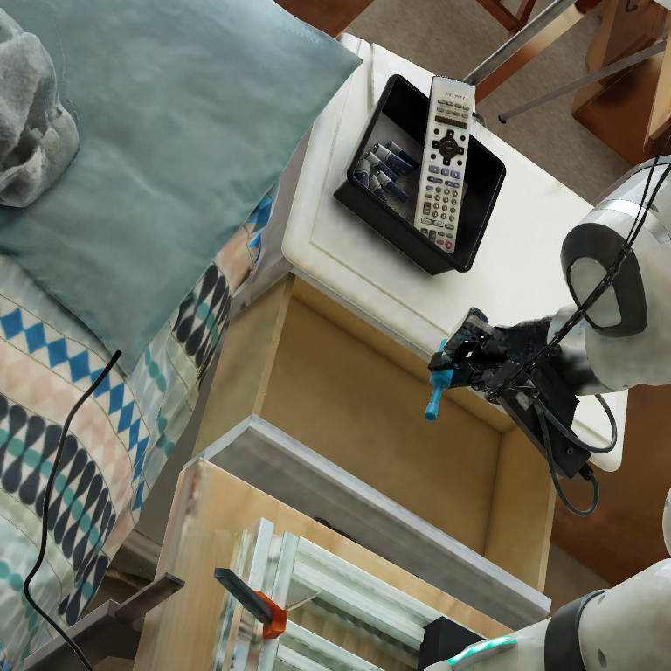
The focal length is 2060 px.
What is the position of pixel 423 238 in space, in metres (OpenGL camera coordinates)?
(0.091, 0.101, -2.133)

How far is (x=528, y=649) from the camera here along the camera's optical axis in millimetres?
1589

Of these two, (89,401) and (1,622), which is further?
(89,401)

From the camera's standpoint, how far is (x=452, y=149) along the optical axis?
2.192 m

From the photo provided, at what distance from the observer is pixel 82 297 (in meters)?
1.935

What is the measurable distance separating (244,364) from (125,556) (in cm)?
50.3

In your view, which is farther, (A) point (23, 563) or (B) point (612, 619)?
(A) point (23, 563)

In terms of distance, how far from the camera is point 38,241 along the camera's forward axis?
6.324 ft

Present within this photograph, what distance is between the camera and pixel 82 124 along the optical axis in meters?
1.984

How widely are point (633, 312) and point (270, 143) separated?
0.445 meters

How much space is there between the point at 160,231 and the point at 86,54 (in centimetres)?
19.5

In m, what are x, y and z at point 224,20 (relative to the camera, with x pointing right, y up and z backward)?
(-0.112, 0.319, -2.079)

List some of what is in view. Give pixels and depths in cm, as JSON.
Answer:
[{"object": "large battery", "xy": [396, 162], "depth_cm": 219.7}, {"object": "silver remote control", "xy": [438, 167], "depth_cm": 218.3}]

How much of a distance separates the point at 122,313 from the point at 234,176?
19.7 centimetres

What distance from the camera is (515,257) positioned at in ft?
7.553

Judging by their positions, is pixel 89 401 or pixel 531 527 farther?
pixel 531 527

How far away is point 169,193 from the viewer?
1.991 meters

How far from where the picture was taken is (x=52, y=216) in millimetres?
1933
